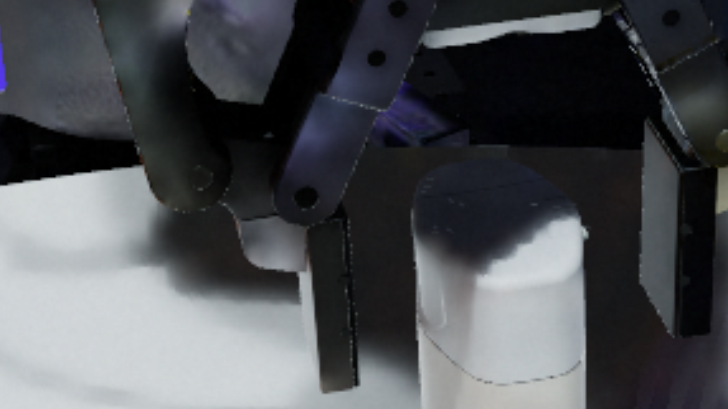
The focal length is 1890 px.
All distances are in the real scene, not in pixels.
Measured point to point, pixel (361, 257) and pixel (475, 257) are 0.228 meters apart.
The extra depth of pixel (361, 257) over pixel (442, 191) is 0.206 meters.
In camera coordinates, pixel (87, 166) has a depth of 0.839 meters.
As the crow flies, pixel (442, 191) to pixel (526, 336) is 0.037 meters.
